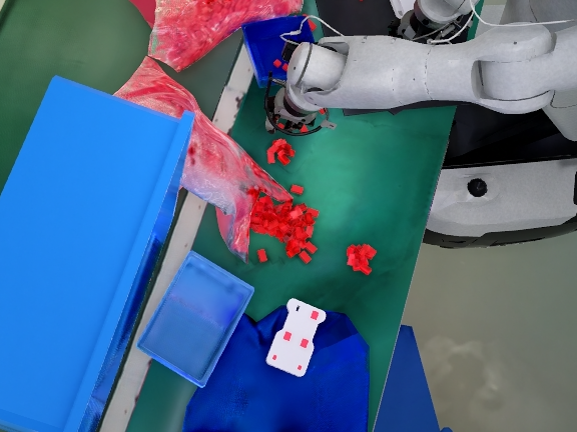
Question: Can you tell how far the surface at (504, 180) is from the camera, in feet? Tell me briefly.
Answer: The depth is 7.1 feet.

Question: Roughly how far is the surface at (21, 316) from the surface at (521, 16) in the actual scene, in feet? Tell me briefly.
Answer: Just about 3.6 feet.

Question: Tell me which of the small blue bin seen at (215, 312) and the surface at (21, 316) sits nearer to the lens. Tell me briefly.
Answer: The surface at (21, 316), by the look of it.

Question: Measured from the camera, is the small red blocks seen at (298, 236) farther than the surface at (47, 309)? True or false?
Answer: true

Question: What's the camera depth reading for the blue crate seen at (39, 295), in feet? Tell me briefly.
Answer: Close to 3.4 feet.

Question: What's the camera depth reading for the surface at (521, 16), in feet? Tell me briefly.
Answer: Its depth is about 5.5 feet.

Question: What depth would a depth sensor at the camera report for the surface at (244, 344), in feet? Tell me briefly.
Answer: It's 5.1 feet away.

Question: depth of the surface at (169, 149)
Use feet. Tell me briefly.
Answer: Roughly 3.7 feet.

